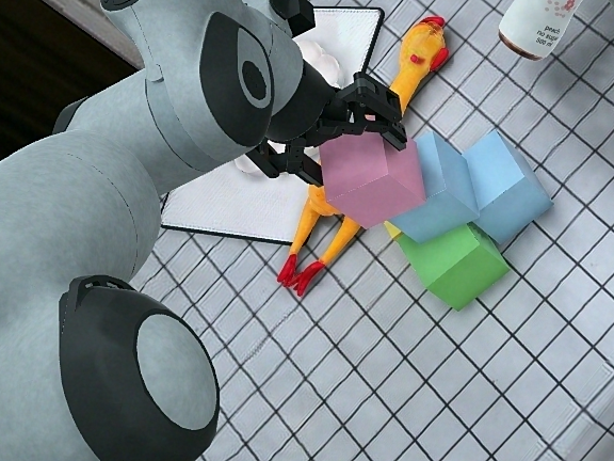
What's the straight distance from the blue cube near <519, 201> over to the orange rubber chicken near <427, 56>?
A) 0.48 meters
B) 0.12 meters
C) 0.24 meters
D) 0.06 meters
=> C) 0.24 meters
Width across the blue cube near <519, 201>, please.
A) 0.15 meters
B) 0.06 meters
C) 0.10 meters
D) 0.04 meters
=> C) 0.10 meters
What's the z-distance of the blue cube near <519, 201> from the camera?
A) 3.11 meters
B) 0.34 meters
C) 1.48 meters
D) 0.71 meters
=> C) 1.48 meters
